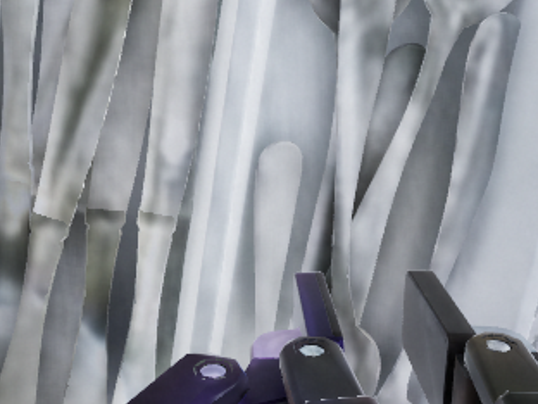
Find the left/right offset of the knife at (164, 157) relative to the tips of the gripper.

54 mm left

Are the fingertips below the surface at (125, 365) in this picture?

nope

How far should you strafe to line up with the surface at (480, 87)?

44 mm right

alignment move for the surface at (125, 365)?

71 mm left and 42 mm down

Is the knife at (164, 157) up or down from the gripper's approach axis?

up

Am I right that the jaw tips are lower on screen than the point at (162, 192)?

yep

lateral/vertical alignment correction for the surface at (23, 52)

94 mm left and 61 mm up

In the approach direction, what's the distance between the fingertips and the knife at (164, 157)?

48 mm

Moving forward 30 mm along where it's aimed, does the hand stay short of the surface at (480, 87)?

yep

